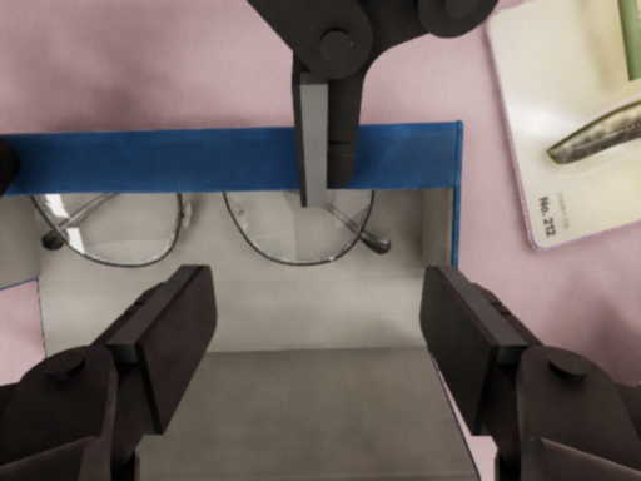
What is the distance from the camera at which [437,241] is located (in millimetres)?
117

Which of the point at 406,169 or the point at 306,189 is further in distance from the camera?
the point at 406,169

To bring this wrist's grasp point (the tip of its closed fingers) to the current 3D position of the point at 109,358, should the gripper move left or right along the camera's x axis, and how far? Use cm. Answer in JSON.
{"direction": "left", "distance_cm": 3.4}

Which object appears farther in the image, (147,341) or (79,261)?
(79,261)

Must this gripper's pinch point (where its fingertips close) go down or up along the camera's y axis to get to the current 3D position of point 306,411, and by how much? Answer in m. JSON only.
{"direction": "down", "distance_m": 0.042}

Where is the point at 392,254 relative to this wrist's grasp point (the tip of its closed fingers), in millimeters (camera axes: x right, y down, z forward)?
(30, -10, 40)

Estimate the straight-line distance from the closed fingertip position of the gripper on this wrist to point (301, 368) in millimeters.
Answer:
49

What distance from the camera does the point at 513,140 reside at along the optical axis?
5.21 inches

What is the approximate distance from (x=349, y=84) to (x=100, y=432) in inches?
2.65

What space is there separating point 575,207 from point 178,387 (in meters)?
0.15

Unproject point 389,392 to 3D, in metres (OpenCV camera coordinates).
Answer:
(0.025, 0.055, 0.120)

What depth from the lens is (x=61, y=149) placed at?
0.10 m

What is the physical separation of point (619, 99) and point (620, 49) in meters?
0.02

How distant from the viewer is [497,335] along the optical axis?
0.201ft

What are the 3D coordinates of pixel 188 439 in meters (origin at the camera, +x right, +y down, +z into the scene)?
(-0.042, 0.063, 0.106)

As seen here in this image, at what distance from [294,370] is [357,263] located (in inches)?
1.92

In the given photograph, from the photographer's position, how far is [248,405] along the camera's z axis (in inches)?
4.59

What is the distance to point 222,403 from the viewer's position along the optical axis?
0.12 m

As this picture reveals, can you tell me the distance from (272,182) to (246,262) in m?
0.04

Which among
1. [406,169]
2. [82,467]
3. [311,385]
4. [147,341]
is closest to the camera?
[82,467]

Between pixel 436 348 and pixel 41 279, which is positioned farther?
pixel 41 279

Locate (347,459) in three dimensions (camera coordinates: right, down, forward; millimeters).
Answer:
(8, 66, 100)

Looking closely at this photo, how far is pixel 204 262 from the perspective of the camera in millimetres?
135

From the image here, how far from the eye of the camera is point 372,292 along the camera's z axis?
138 millimetres

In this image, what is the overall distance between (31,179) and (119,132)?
0.101 feet

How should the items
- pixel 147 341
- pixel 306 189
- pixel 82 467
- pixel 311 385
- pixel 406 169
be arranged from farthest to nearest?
1. pixel 311 385
2. pixel 406 169
3. pixel 306 189
4. pixel 147 341
5. pixel 82 467

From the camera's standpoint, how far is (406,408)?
114mm
